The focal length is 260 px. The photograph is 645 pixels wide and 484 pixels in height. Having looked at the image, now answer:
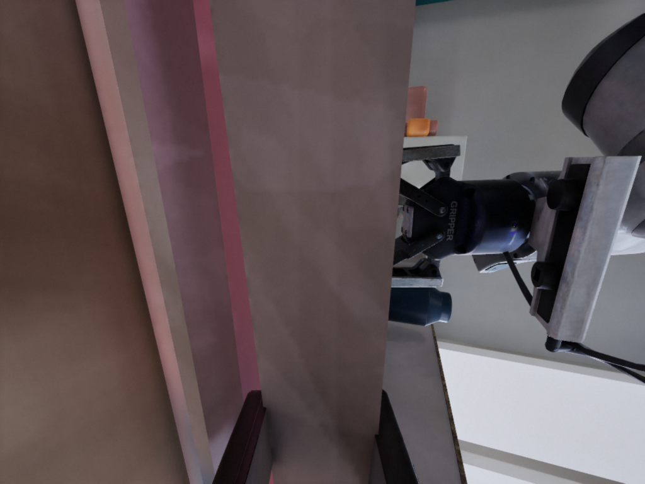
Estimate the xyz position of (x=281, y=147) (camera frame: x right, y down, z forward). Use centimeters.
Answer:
(-0.7, -1.5, 4.2)

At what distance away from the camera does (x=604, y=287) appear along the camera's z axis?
1.198 meters

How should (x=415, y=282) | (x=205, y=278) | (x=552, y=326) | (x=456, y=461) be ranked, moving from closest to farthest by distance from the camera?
(x=205, y=278)
(x=552, y=326)
(x=415, y=282)
(x=456, y=461)

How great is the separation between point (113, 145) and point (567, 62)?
5.716 feet

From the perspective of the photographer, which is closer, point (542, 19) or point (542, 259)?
point (542, 259)

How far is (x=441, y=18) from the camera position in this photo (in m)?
1.263

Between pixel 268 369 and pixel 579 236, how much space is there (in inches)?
8.68

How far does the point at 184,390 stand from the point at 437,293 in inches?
34.31

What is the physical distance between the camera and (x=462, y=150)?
0.952m

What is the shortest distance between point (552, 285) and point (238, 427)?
0.773 ft

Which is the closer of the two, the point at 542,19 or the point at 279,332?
the point at 279,332

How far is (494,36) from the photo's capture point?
1212 millimetres

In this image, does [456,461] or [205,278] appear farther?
[456,461]

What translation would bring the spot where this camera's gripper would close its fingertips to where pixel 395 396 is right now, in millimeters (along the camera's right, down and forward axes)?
(174, 313, 540)

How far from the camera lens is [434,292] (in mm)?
829

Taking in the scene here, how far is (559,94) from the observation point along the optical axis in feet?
3.832

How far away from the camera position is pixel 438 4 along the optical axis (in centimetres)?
126.0

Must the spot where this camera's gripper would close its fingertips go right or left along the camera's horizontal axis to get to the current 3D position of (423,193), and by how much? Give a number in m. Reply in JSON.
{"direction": "right", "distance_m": 0.094}

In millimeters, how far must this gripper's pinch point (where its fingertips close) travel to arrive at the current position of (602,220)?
213

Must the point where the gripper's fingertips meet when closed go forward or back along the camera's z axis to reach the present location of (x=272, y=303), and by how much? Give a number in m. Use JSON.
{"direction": "back", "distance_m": 0.023}

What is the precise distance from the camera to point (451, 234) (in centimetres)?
25.9

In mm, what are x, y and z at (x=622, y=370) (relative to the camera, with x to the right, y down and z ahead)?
(232, 100, 201)

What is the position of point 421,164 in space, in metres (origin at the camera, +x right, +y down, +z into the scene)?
(0.377, -0.295, 0.995)

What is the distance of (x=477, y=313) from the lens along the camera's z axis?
4.464ft

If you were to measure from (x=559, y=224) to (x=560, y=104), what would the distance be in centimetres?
145.2

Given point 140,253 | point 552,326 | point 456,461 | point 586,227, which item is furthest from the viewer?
point 456,461

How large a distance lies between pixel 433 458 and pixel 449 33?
1659 mm
